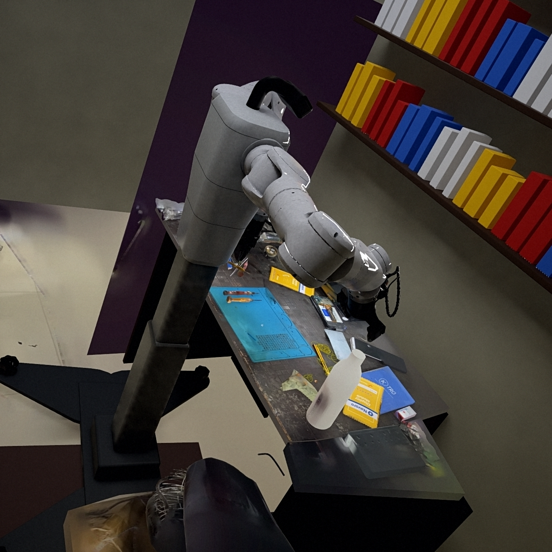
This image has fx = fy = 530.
Distance (the white edged phone at pixel (372, 350), the blue work mat at pixel (270, 342)): 0.37 m
the opened phone at pixel (330, 310) vs the white bottle at pixel (339, 388) farther: the opened phone
camera-nearest of the white edged phone at pixel (372, 350) and the spot at (108, 403): the white edged phone at pixel (372, 350)
the spot at (252, 241) vs the spot at (209, 244) nearer: the spot at (209, 244)
the blue work mat at pixel (270, 342) distance from lens: 1.54 m
